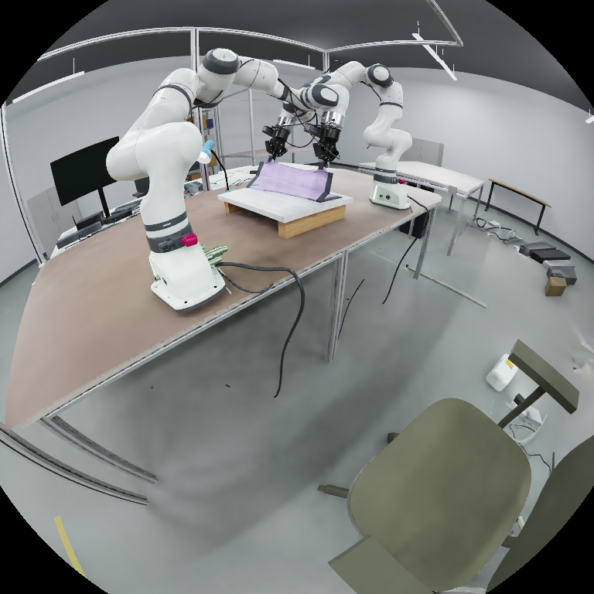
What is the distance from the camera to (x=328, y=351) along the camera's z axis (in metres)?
1.234

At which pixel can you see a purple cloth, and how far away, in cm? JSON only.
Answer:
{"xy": [316, 191], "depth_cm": 87.0}

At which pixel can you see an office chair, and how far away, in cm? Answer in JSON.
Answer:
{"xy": [438, 476], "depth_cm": 39.6}

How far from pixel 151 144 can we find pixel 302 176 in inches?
26.60

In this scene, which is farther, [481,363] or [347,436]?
[481,363]

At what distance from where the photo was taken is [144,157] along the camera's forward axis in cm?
36.3

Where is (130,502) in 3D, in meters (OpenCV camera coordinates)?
(-0.652, 0.804, 0.539)

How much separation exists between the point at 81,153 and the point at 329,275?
2.033m

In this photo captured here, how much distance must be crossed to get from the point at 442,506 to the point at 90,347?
90.8 cm

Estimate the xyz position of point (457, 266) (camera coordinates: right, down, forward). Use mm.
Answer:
(1597, -304, 2036)

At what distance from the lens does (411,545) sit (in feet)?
0.903

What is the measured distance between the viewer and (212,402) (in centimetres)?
107.2

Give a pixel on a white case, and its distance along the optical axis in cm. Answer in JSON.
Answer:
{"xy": [505, 366], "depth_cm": 100.2}

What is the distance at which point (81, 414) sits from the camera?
89.4cm

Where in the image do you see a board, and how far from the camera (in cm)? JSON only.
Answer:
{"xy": [296, 208], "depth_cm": 79.5}

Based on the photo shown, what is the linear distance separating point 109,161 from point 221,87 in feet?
1.198

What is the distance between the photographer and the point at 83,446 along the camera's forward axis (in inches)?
16.56

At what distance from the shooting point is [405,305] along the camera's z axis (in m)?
1.612

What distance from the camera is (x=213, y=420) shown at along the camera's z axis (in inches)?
39.24

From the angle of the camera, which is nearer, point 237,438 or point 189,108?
point 189,108

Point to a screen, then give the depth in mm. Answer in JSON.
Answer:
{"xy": [68, 178], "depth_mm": 900}

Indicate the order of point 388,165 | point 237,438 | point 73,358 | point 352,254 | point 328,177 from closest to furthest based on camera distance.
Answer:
point 73,358 < point 328,177 < point 237,438 < point 388,165 < point 352,254
